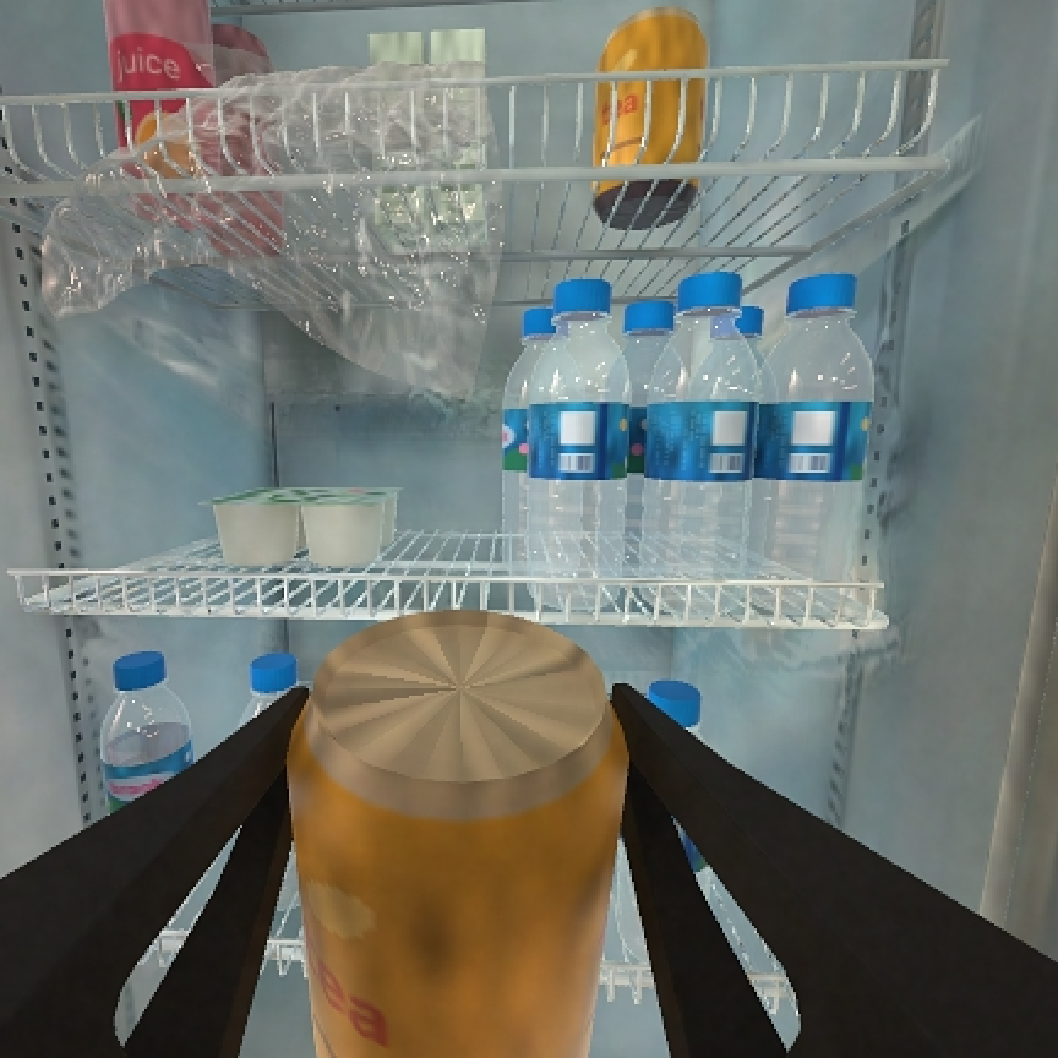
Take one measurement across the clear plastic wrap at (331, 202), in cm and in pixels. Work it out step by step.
Physical size ≈ 17.3 cm
Edge pixels: (102, 158), (501, 236)
Size in pixels = √((501 − 102)² + (236 − 158)²) = 407 px
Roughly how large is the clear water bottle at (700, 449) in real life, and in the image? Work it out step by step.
Physical size ≈ 13.5 cm
Edge pixels: (694, 577), (708, 306)
Size in pixels = √((708 − 694)² + (577 − 306)²) = 271 px
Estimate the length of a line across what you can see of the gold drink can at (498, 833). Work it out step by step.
Physical size ≈ 5.1 cm
Edge pixels: (294, 833), (619, 833)
Size in pixels = 619 − 294 = 325 px
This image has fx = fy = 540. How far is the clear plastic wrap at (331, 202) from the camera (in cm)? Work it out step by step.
Depth = focal length × physical size ÷ size in pixels = 540 × 17.3 ÷ 407 = 23.0 cm
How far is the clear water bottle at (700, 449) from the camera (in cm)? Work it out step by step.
Depth = focal length × physical size ÷ size in pixels = 540 × 13.5 ÷ 271 = 26.9 cm
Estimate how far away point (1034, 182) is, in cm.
22.6
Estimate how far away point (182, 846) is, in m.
0.065
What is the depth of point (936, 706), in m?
0.275
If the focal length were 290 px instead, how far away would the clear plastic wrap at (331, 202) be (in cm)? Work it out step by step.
Depth = focal length × physical size ÷ size in pixels = 290 × 17.3 ÷ 407 = 12.3 cm
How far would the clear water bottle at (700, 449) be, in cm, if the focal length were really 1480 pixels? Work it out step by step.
Depth = focal length × physical size ÷ size in pixels = 1480 × 13.5 ÷ 271 = 73.7 cm
